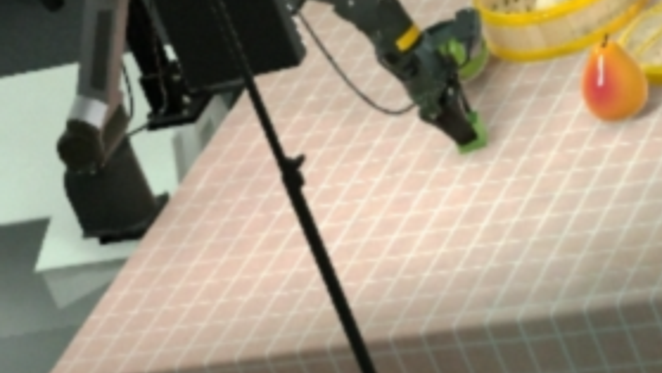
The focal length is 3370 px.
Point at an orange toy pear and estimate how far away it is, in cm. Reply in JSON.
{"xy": [618, 74], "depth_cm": 393.7}
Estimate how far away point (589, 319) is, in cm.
362.2
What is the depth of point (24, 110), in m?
4.672
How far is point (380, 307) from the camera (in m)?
3.775
